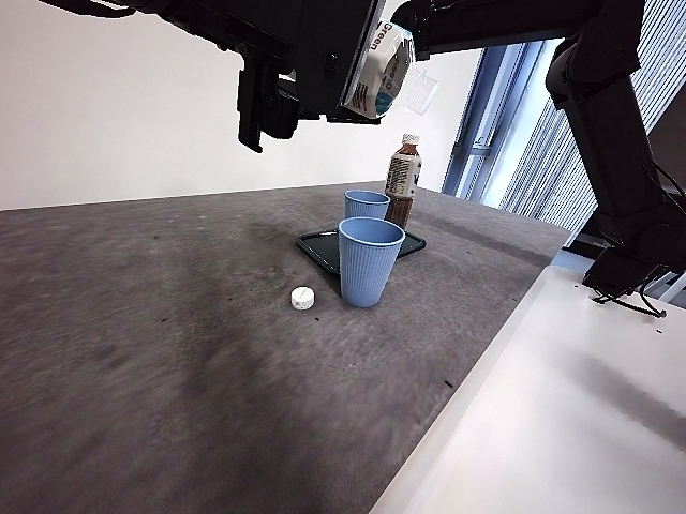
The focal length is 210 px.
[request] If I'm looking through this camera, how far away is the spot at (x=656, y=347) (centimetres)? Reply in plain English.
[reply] The spot at (x=656, y=347) sits about 27.1 cm away.
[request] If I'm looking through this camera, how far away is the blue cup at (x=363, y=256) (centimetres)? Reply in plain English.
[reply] The blue cup at (x=363, y=256) sits about 23.6 cm away.
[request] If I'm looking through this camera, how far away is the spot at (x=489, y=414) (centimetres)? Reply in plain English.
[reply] The spot at (x=489, y=414) sits about 18.7 cm away.
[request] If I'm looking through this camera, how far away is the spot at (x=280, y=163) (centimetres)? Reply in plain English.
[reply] The spot at (x=280, y=163) sits about 75.7 cm away.
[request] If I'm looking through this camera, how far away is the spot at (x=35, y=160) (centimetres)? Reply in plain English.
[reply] The spot at (x=35, y=160) sits about 44.0 cm away.
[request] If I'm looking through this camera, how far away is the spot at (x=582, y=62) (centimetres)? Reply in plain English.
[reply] The spot at (x=582, y=62) sits about 26.2 cm away.
